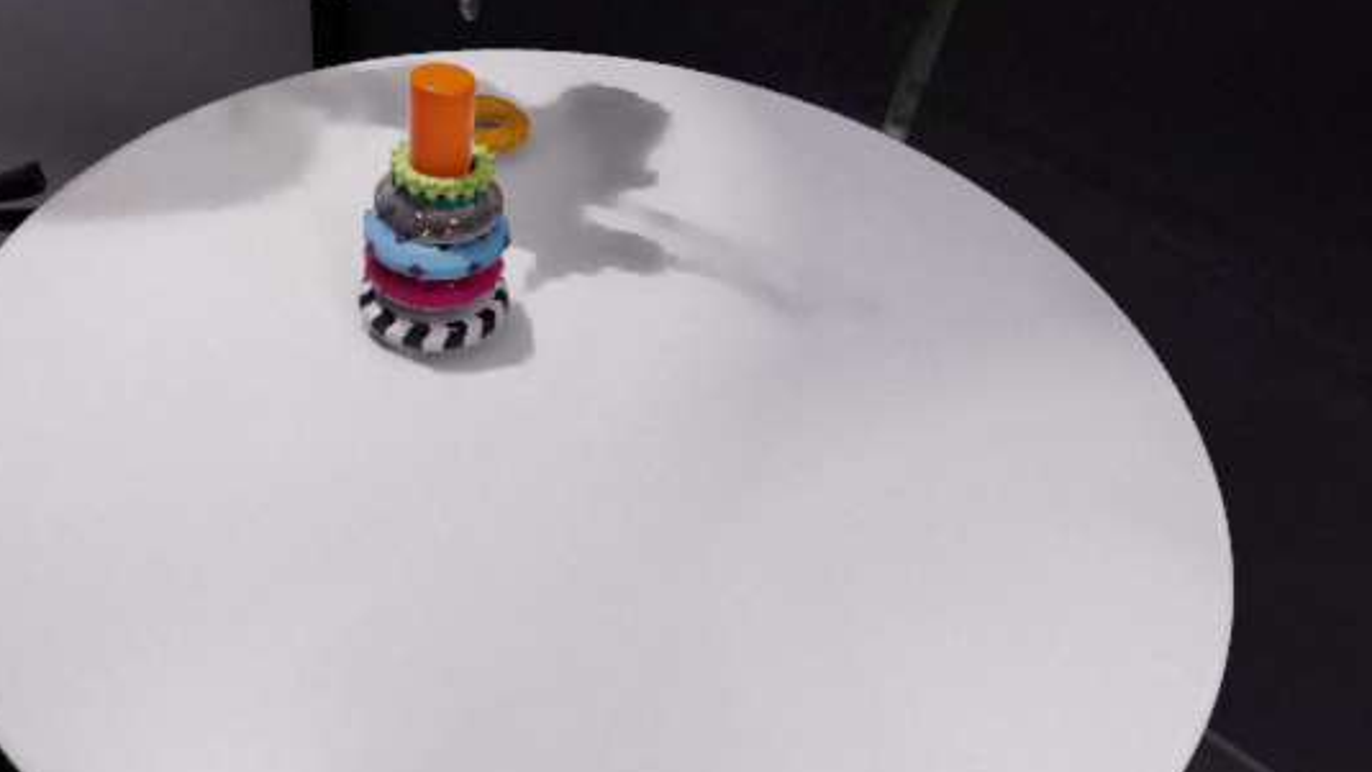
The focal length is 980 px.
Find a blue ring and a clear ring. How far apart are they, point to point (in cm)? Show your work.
Blue ring: pixel (375, 232), depth: about 64.9 cm
Clear ring: pixel (444, 226), depth: about 63.1 cm
Gap in the image plane: about 5.1 cm
Depth gap = 64.9 - 63.1 = 1.8 cm
Distance = sqrt(gap in the image plane^2 + depth gap^2) = sqrt(5.1^2 + 1.8^2) = 5.4 cm
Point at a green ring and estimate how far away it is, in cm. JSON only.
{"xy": [401, 173], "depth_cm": 62.2}
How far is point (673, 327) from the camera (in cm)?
76.3
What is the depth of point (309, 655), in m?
0.502
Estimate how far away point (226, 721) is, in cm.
46.9
